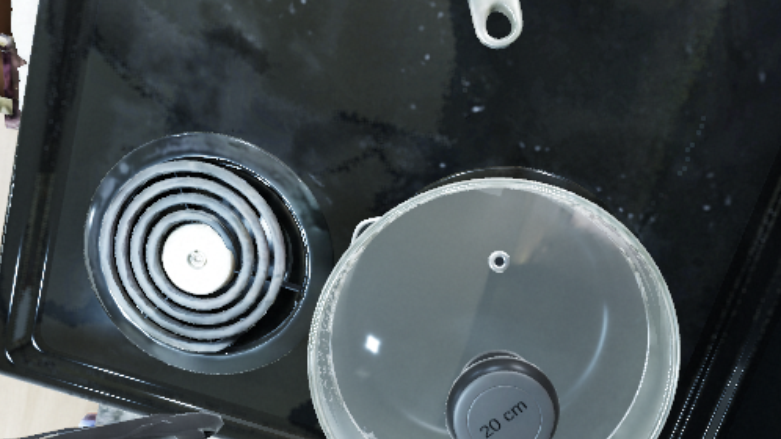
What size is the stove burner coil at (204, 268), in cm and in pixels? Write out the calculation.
True size ≈ 14.0 cm
Opposite edges: (133, 177), (250, 328)
Apparent size = √((250 − 133)² + (328 − 177)²) = 191 px
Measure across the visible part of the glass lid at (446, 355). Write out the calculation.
True size ≈ 20.6 cm
Opposite edges: (307, 355), (680, 355)
Apparent size = 680 − 307 = 373 px
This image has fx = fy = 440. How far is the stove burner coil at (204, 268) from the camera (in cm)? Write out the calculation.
Depth = focal length × true size / apparent size = 440 × 14.0 / 191 = 32.3 cm
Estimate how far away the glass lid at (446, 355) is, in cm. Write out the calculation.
Depth = focal length × true size / apparent size = 440 × 20.6 / 373 = 24.3 cm
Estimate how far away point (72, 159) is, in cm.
33.7
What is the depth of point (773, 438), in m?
0.315
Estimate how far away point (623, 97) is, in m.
0.327
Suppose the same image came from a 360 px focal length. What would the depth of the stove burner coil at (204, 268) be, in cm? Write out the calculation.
Depth = focal length × true size / apparent size = 360 × 14.0 / 191 = 26.4 cm
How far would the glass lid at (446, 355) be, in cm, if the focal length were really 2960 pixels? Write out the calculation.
Depth = focal length × true size / apparent size = 2960 × 20.6 / 373 = 163.5 cm
